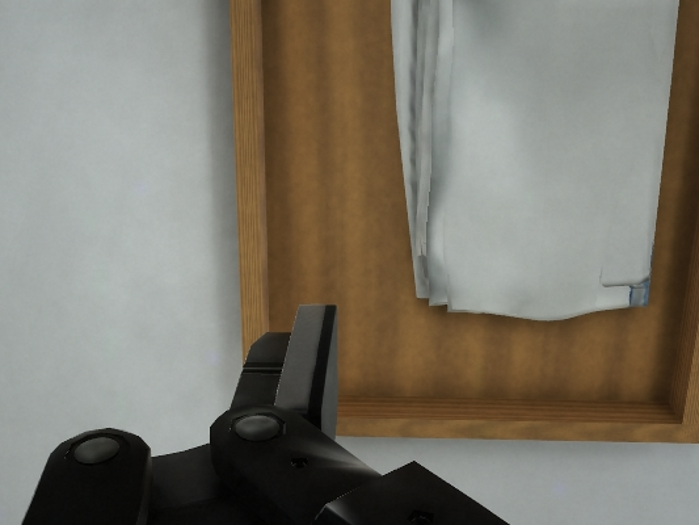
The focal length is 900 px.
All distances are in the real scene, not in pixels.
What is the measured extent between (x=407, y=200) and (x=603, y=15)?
0.294 feet

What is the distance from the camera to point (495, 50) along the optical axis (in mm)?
292

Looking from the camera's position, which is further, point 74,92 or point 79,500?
point 74,92

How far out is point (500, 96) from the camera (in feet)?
0.973

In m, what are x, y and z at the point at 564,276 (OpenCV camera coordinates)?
(0.076, 0.005, 0.320)

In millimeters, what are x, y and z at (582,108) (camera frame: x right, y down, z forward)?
(77, -51, 299)

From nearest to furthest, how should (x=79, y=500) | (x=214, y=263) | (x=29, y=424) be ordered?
(x=79, y=500)
(x=214, y=263)
(x=29, y=424)

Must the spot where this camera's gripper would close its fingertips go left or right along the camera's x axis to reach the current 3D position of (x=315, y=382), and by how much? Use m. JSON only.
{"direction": "left", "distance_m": 0.045}

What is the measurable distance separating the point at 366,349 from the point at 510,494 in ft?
0.304

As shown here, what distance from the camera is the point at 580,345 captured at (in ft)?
1.120

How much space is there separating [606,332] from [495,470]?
0.251 ft

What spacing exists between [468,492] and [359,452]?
0.161 ft

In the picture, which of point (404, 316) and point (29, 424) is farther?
point (29, 424)

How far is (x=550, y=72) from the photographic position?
0.959 ft

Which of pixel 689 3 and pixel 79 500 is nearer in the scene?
pixel 79 500

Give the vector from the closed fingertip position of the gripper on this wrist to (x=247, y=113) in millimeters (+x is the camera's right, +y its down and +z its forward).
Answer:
(-74, -62, 127)

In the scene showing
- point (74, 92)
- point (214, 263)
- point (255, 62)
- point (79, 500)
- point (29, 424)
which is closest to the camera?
point (79, 500)

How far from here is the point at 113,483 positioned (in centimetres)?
10.1

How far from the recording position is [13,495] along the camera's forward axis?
38.1 cm

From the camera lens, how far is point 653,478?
371 millimetres

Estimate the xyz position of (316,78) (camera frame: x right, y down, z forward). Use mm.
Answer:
(-11, -63, 308)

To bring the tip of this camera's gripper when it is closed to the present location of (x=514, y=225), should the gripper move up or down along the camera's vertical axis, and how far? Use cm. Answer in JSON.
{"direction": "up", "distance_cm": 2.6}

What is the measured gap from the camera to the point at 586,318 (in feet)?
1.106

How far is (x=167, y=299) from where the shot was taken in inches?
13.68

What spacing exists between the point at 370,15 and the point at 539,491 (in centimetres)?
20.5

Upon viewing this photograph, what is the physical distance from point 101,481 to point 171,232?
243 mm

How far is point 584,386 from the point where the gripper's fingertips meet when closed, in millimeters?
189
